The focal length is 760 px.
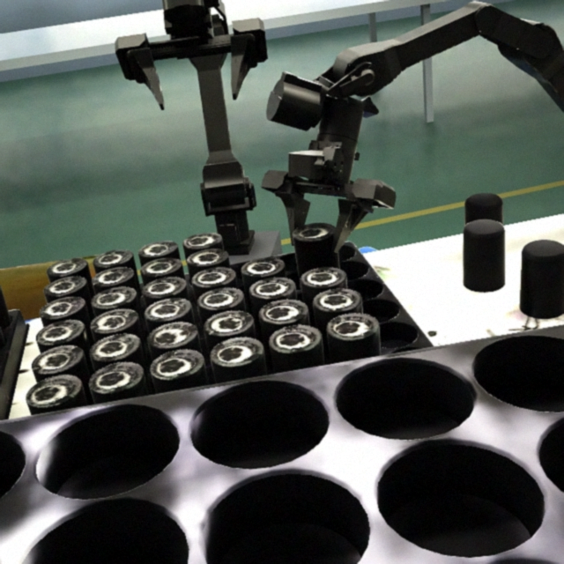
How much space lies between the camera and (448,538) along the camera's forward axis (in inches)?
12.24

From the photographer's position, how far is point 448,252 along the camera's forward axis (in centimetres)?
124.8

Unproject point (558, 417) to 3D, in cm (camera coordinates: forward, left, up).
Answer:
(33.2, -12.0, -5.9)

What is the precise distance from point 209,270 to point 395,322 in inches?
10.53

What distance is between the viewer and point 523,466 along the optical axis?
0.308 metres

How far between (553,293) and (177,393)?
29.87 inches

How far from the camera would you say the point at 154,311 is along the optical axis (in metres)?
0.981

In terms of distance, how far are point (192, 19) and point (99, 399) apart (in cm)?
47.6

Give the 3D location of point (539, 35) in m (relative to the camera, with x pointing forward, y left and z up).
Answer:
(1.038, -0.351, 0.336)

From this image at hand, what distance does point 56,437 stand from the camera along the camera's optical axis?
357mm

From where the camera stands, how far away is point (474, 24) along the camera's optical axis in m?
1.031

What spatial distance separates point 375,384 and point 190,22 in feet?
2.274

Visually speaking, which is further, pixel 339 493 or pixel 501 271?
pixel 501 271

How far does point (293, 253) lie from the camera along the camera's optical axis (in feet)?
4.087

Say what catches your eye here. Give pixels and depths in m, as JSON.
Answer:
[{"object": "black cylinder", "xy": [484, 232], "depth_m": 1.078}]

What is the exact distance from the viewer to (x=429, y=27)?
1031mm

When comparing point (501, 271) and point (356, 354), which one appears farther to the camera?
point (501, 271)

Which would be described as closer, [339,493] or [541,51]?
[339,493]
